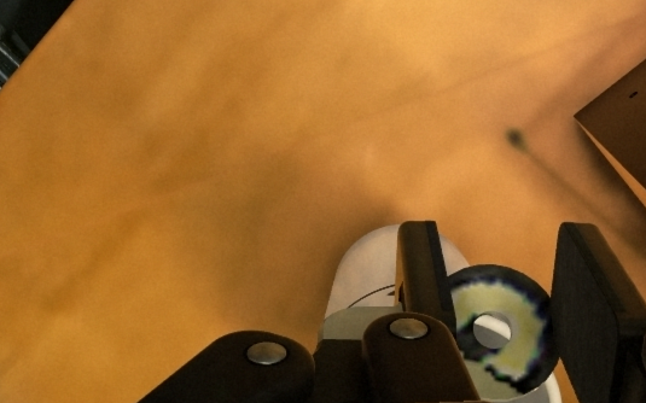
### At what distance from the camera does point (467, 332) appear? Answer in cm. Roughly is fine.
around 17 cm

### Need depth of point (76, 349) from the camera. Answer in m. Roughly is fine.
around 0.36 m

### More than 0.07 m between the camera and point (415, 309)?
yes

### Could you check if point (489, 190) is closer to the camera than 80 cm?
yes

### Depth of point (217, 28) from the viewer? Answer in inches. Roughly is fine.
around 13 in

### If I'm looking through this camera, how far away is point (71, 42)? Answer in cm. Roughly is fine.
around 33 cm

